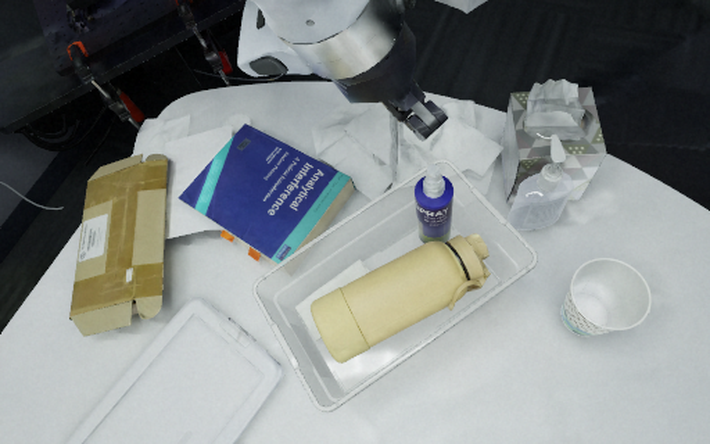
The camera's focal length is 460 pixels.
What's the depth to the clear pump bottle at column 541, row 208? Give it in centimetres. Leave out the unit. 63.5
What's the depth to the yellow cylinder at column 437, row 262? Give it in centimetres. Leave out the unit. 60.6
What's the depth to the white tissue at column 549, row 107? Give it in centimetres. Leave out the unit. 62.7
What's the depth to the blue book at column 260, row 168? Give it in centimetres. Leave out the unit. 78.3
What's the depth to the white patterned paper cup at column 595, row 294? Give it in centimetres. Leave out the unit. 63.4
What's the depth to the brown cardboard box at column 132, row 283? Give it in centimetres. Leave out the unit. 70.4
Tell me which of the spot at column 13, row 369 and the spot at column 50, row 4 sits nearer to the lens. spot at column 13, row 369
What is the depth value of the spot at column 43, row 382? Give it in centimetres. Leave out the unit. 72.6
